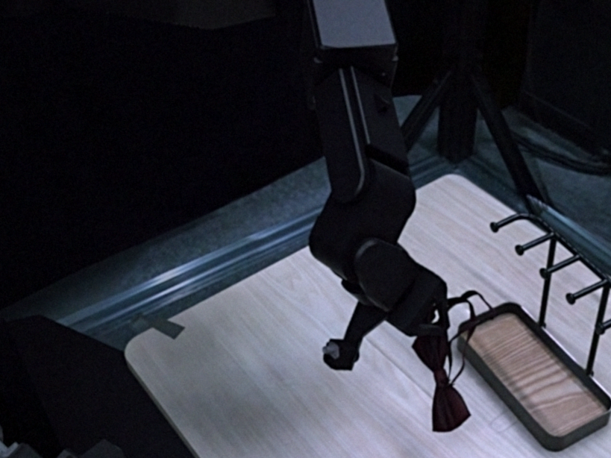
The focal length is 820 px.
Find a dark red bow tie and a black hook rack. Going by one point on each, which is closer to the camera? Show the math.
Dark red bow tie: pixel (445, 421), depth ≈ 88.8 cm
Black hook rack: pixel (508, 357), depth ≈ 103.5 cm
Depths: 88.8 < 103.5
Closer to the camera: dark red bow tie
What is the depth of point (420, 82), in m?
2.44
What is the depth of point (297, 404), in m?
0.99
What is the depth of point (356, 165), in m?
0.76
